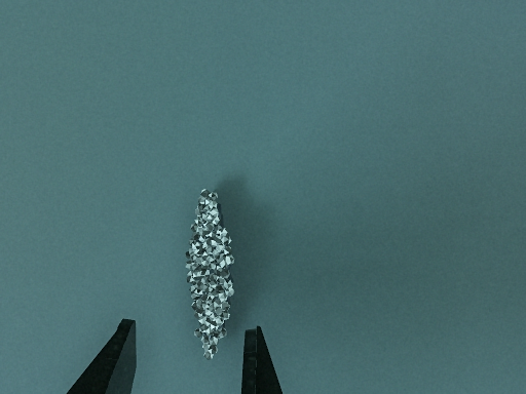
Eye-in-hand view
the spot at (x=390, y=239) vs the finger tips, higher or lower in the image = Higher.
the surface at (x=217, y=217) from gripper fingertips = 3 centimeters.
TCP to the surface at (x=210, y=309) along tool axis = 1 centimeter.
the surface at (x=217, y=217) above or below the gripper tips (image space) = Above.
